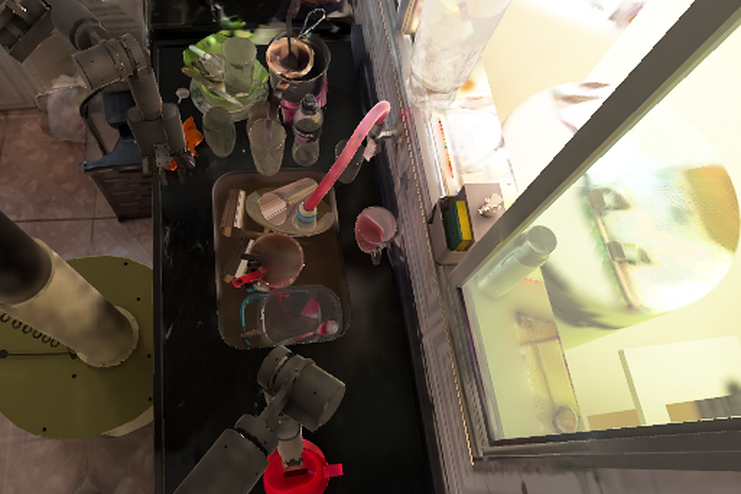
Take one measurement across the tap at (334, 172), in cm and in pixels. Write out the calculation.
Actual span ≈ 29.2 cm
Opposite edges: (297, 231), (381, 101)
Apparent span = √((381 − 297)² + (231 − 101)²) = 155 px
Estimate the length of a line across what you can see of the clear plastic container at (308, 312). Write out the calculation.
Actual span ≈ 19.6 cm
Opposite edges: (257, 318), (340, 310)
Apparent span = √((340 − 257)² + (318 − 310)²) = 83 px
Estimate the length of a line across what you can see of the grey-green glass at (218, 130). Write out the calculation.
Actual span ≈ 11.5 cm
Opposite edges: (218, 106), (218, 155)
Apparent span = 155 − 106 = 49 px
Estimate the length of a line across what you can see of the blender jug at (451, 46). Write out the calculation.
Actual span ≈ 13.0 cm
Opposite edges: (417, 27), (478, 61)
Apparent span = √((478 − 417)² + (61 − 27)²) = 70 px
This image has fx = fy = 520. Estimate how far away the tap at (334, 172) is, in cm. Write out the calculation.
Depth = focal length × actual span / apparent span = 520 × 29.2 / 155 = 98.0 cm
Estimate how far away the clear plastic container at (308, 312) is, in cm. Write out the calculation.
Depth = focal length × actual span / apparent span = 520 × 19.6 / 83 = 122.8 cm
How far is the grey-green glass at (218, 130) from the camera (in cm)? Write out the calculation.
Depth = focal length × actual span / apparent span = 520 × 11.5 / 49 = 122.0 cm
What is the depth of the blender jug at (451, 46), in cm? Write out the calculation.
Depth = focal length × actual span / apparent span = 520 × 13.0 / 70 = 96.6 cm
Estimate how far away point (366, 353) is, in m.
1.167
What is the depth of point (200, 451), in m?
1.061
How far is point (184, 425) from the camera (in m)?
1.075
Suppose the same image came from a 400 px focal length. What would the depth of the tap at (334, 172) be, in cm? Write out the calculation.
Depth = focal length × actual span / apparent span = 400 × 29.2 / 155 = 75.4 cm
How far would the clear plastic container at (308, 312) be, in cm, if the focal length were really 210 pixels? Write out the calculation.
Depth = focal length × actual span / apparent span = 210 × 19.6 / 83 = 49.6 cm
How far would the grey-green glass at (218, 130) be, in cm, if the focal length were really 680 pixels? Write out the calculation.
Depth = focal length × actual span / apparent span = 680 × 11.5 / 49 = 159.6 cm
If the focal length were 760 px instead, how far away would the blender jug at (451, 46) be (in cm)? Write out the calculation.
Depth = focal length × actual span / apparent span = 760 × 13.0 / 70 = 141.1 cm
